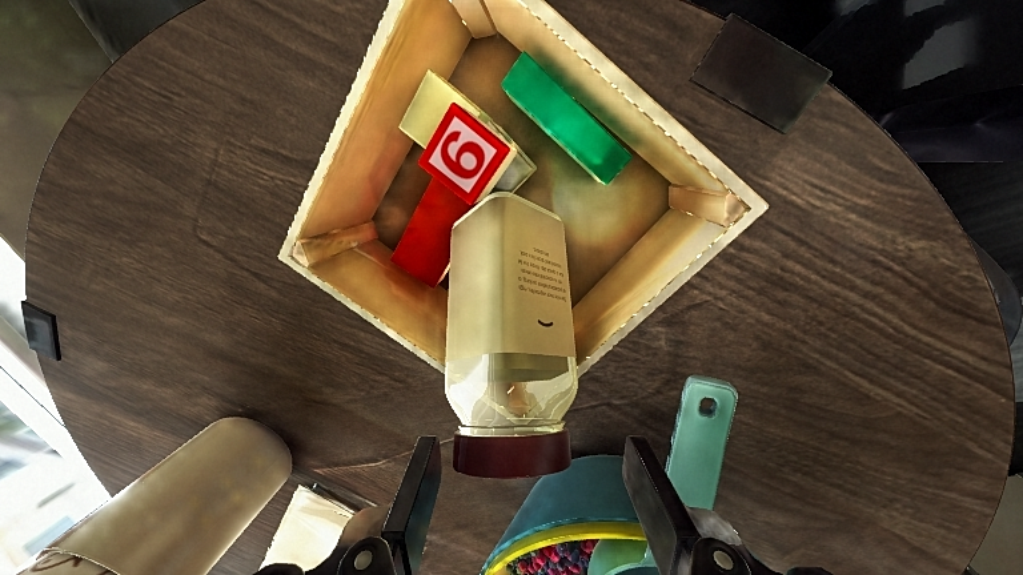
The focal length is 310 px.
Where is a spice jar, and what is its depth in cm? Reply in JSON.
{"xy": [490, 296], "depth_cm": 11.3}
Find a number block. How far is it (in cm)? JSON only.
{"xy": [457, 153], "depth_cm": 11.2}
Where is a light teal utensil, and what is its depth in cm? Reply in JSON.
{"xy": [709, 429], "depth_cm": 13.4}
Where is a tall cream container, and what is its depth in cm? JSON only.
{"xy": [217, 462], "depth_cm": 22.5}
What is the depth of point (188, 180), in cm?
19.4
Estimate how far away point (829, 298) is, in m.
0.167
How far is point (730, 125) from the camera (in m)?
0.146
